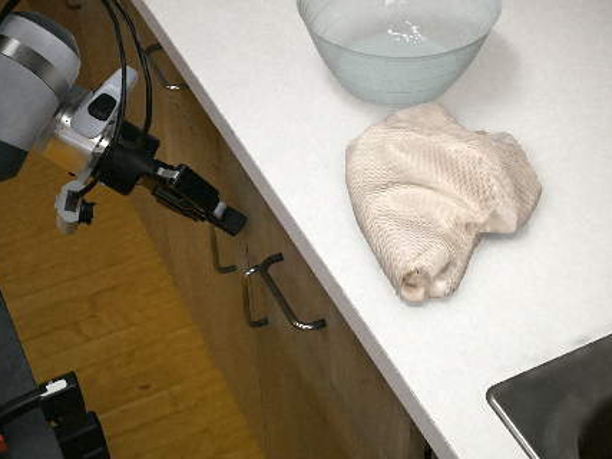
Measured from the camera, the closer of pixel <307, 416> and the beige towel at <443, 204> is the beige towel at <443, 204>.
Pixel <116, 343> is at a depth of 1.9m.
The scene depth at pixel <65, 0> is 1.8m.
The image puts pixel <115, 408> at a depth of 1.8m.
